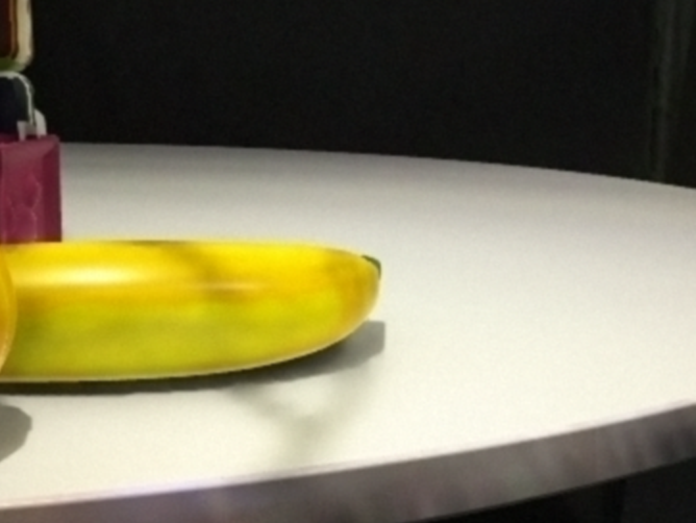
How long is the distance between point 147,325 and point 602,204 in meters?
0.49

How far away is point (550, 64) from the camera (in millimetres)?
1181

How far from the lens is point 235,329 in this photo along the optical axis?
0.27 m

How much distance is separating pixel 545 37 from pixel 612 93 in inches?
3.75

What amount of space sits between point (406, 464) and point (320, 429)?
0.082 ft

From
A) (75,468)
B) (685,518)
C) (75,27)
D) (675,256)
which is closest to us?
(75,468)

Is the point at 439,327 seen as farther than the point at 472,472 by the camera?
Yes

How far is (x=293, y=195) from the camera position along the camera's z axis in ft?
2.33

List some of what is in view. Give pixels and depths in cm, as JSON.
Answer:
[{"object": "yellow banana", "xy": [335, 291], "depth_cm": 28.7}]

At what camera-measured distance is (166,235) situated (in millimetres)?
523

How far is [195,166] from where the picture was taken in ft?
2.98

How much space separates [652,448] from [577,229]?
1.077 feet

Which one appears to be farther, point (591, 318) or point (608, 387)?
point (591, 318)

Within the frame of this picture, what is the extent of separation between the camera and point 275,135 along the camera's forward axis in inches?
49.89

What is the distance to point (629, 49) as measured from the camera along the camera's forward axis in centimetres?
115.9

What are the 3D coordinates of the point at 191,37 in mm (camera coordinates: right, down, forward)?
(-184, -263, 1272)

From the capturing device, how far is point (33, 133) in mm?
400

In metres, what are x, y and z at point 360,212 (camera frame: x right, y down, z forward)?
(0.007, -0.029, 0.630)
